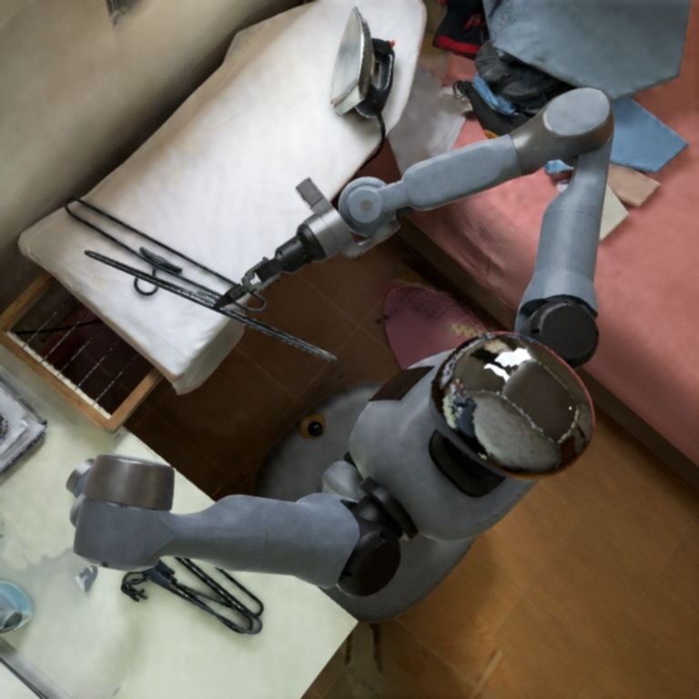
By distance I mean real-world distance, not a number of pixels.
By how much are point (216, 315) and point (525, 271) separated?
86.5 centimetres

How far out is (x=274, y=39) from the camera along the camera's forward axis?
1.693 meters

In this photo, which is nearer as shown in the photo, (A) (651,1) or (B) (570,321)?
(B) (570,321)

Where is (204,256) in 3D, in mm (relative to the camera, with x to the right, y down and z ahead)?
(-282, -181, 1574)

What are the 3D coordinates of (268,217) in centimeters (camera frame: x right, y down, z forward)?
(-16.0, -26.3, 161.1)

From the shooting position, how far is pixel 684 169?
207.2cm

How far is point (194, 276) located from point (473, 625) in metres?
1.358

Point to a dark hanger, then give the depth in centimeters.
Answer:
(153, 576), 150.1 centimeters

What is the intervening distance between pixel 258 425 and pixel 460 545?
0.658 meters

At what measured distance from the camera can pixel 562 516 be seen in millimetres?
2412

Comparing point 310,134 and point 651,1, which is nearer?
point 310,134

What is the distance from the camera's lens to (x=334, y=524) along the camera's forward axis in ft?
3.313

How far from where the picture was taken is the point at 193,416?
2290mm

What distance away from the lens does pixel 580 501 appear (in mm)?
2429

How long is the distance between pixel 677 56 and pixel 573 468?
1.176 m

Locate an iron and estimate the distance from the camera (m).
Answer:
(348,72), 1.625 m

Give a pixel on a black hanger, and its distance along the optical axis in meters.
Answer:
(148,278), 1.298 meters

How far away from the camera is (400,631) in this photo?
89.53 inches

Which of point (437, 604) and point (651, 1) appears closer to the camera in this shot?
point (651, 1)

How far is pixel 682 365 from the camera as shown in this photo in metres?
1.981
